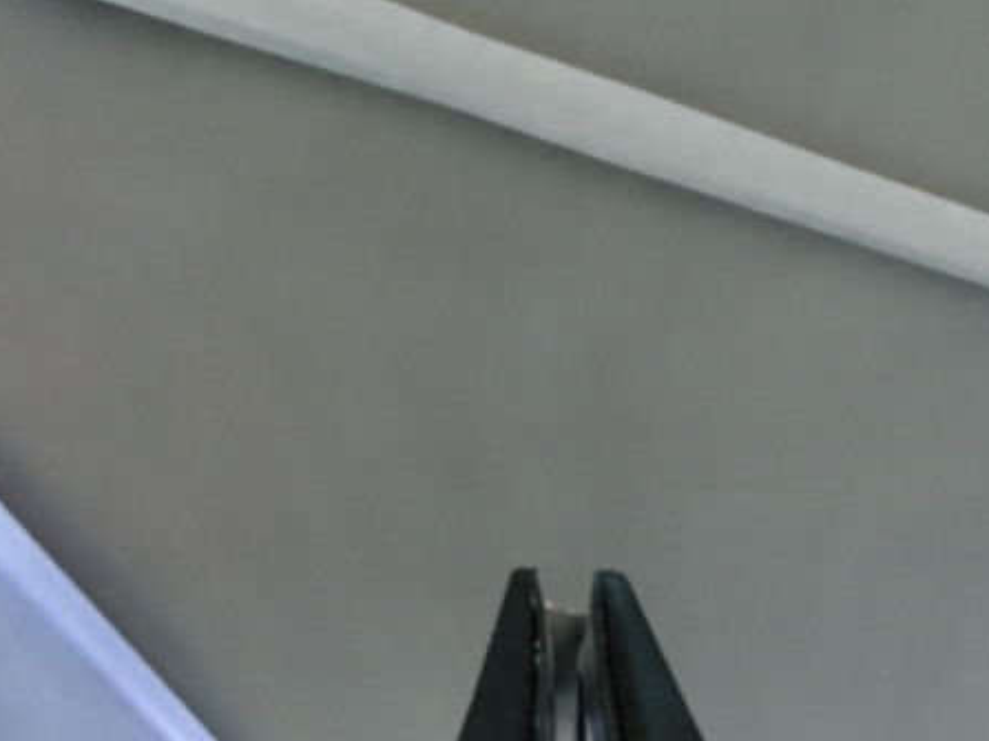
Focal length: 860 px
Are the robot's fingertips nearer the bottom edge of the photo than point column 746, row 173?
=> yes
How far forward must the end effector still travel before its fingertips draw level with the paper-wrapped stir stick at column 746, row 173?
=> 2.8 cm
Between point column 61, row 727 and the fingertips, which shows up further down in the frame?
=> point column 61, row 727
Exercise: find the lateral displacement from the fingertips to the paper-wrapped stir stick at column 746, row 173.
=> right: 2.2 cm
